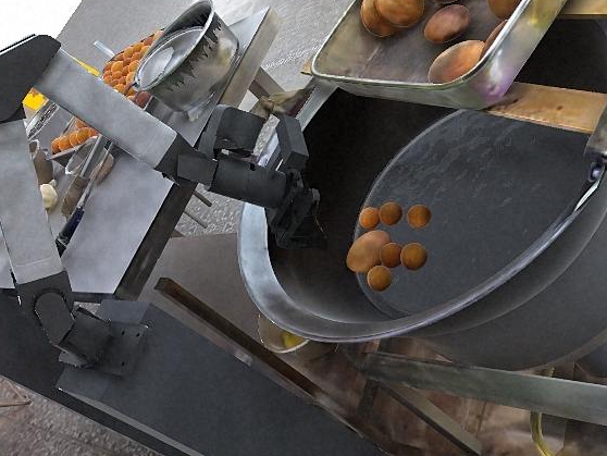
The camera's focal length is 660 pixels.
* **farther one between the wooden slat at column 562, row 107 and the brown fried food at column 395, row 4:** the brown fried food
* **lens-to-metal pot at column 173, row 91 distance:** 110.9 centimeters
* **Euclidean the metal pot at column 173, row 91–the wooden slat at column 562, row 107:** 64.3 centimeters
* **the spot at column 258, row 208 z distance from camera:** 106.8 centimeters
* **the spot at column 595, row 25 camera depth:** 81.8 centimeters
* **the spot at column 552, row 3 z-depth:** 77.6 centimeters
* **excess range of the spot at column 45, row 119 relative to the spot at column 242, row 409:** 68.5 centimeters
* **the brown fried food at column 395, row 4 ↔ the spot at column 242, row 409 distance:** 63.7 centimeters
